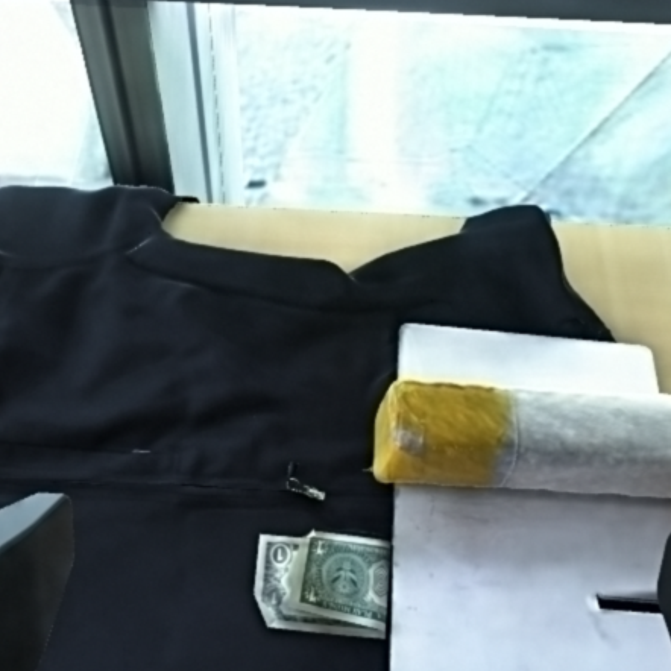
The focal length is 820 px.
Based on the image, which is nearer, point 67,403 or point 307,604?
point 307,604

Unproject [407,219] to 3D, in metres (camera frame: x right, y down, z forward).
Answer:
(0.065, -0.104, 0.747)

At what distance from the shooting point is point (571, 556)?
1.814 feet

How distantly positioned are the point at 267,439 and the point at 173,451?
0.226ft

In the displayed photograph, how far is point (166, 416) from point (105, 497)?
72mm

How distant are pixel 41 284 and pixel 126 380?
116 mm

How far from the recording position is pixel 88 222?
0.69 metres

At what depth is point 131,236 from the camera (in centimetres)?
68.4

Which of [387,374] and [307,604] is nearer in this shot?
[307,604]

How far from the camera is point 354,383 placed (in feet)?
2.06

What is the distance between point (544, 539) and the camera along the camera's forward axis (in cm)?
55.8

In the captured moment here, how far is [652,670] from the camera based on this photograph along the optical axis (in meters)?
0.51

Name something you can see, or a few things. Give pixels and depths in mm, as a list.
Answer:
- green banknotes [315,580]: 525 mm

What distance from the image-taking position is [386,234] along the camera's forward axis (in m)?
0.73

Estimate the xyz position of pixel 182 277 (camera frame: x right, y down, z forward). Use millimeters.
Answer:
(-122, -46, 649)

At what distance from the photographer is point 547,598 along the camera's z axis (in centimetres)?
53.5

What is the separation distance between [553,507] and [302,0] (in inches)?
16.22
